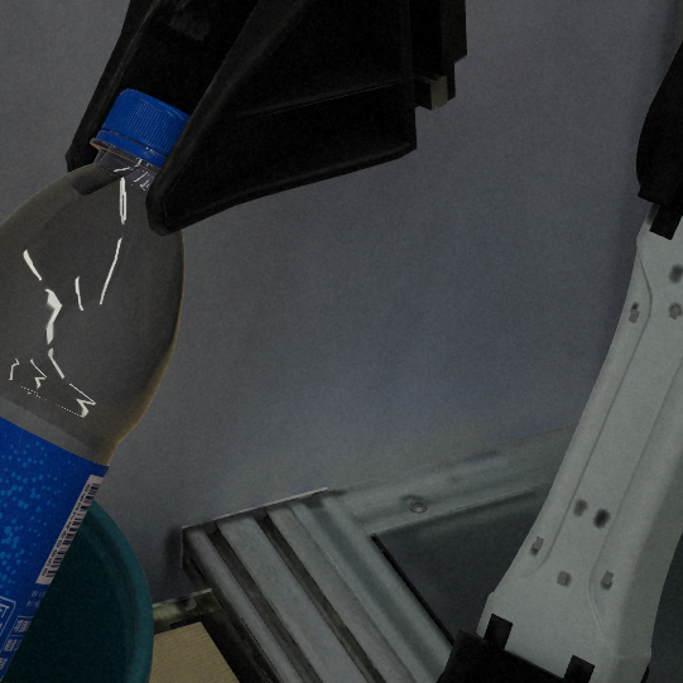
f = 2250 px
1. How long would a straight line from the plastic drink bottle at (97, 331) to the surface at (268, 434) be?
The plastic drink bottle at (97, 331) and the surface at (268, 434) are 66.4 centimetres apart.
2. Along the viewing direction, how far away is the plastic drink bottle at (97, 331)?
The plastic drink bottle at (97, 331) appears at a camera distance of 57.8 centimetres.
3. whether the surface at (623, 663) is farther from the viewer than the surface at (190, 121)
yes
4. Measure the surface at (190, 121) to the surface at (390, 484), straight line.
The surface at (190, 121) and the surface at (390, 484) are 70.9 centimetres apart.
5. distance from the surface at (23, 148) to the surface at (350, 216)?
The distance separating the surface at (23, 148) and the surface at (350, 216) is roughly 19.7 centimetres.
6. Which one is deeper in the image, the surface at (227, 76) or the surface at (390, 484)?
Comparing the surface at (390, 484) with the surface at (227, 76), the object at greater depth is the surface at (390, 484).
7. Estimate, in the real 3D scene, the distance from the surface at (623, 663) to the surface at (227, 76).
Between the surface at (623, 663) and the surface at (227, 76), the distance is 42.4 centimetres.
